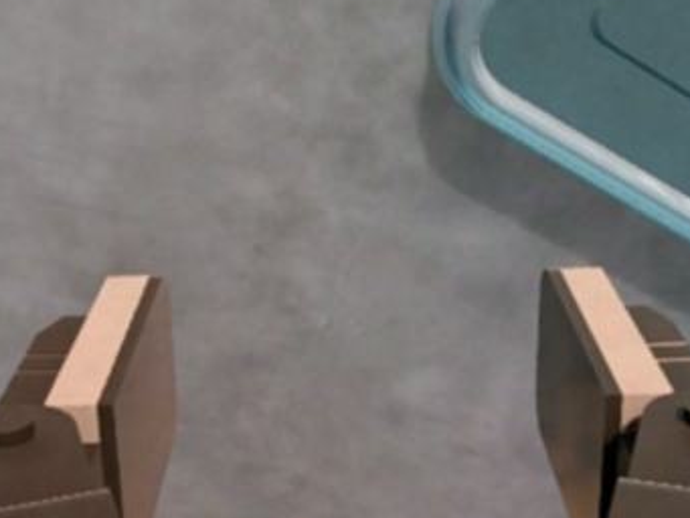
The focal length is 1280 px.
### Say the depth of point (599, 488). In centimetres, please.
Roughly 12.5 cm.

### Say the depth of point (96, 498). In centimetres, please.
Roughly 9.4 cm.

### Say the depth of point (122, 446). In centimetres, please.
Roughly 12.6 cm.

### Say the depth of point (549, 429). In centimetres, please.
Roughly 15.3 cm.

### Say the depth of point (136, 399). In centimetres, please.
Roughly 13.4 cm.

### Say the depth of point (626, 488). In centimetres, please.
Roughly 9.4 cm.

